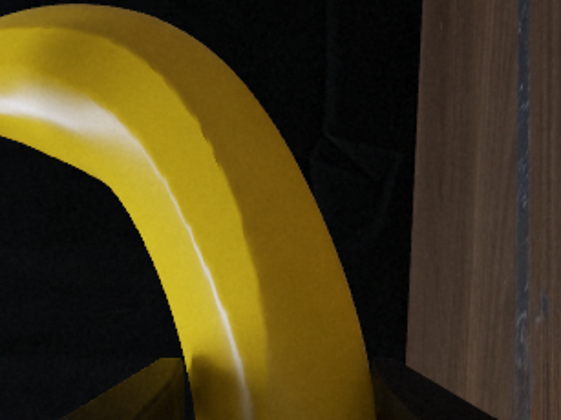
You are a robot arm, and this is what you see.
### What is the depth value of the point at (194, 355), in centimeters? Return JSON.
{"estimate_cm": 14.9}

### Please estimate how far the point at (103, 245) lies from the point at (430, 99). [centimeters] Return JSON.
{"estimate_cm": 33.9}

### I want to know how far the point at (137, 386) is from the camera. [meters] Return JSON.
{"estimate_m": 0.128}

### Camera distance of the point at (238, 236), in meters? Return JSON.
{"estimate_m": 0.147}

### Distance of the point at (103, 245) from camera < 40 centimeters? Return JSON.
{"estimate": false}

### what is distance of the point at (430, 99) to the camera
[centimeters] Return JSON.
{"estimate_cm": 77.2}

